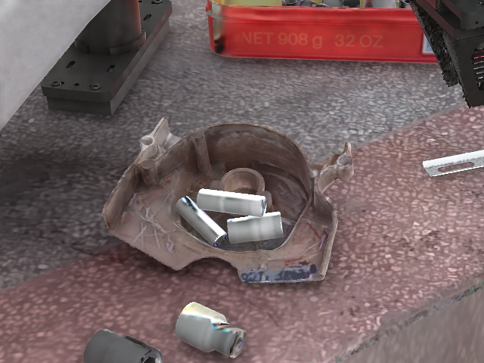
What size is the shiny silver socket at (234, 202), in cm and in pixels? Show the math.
Actual size ≈ 5.2 cm
Opposite edges: (196, 198), (266, 207)
Size in pixels = √((266 − 196)² + (207 − 198)²) = 71 px
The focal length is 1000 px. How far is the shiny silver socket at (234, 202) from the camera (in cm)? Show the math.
Distance from the camera = focal length × actual size ÷ size in pixels = 1000 × 5.2 ÷ 71 = 73.2 cm
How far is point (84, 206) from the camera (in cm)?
81.4
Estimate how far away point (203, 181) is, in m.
0.798
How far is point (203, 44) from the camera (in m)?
1.040
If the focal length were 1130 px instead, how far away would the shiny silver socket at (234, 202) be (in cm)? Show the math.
Distance from the camera = focal length × actual size ÷ size in pixels = 1130 × 5.2 ÷ 71 = 82.8 cm
